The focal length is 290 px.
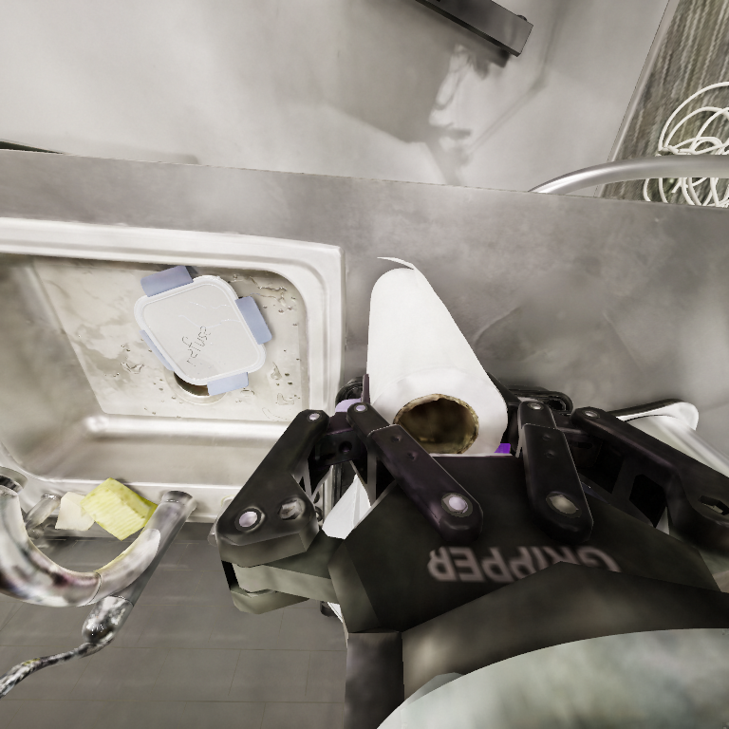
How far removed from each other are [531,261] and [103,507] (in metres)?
0.702

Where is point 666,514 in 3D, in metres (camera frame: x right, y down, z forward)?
(0.084, 0.042, 0.080)

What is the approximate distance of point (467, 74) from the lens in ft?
2.865

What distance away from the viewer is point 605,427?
10.3 cm

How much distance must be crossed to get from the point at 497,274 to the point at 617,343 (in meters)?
0.189

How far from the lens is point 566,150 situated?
0.965 meters

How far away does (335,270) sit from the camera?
31.0 centimetres

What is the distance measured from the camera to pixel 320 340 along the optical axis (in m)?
0.352

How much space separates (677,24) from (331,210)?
1.359 meters

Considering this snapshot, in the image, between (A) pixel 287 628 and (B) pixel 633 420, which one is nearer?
(B) pixel 633 420

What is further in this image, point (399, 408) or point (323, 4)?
point (323, 4)

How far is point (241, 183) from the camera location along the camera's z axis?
275 millimetres

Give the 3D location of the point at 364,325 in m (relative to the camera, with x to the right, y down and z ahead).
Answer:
(0.001, -0.048, 0.345)

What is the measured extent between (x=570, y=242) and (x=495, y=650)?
1.227 feet

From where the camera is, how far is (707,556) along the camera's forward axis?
68 millimetres

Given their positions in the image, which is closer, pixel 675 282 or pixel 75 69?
pixel 675 282

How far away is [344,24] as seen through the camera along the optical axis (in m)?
0.821
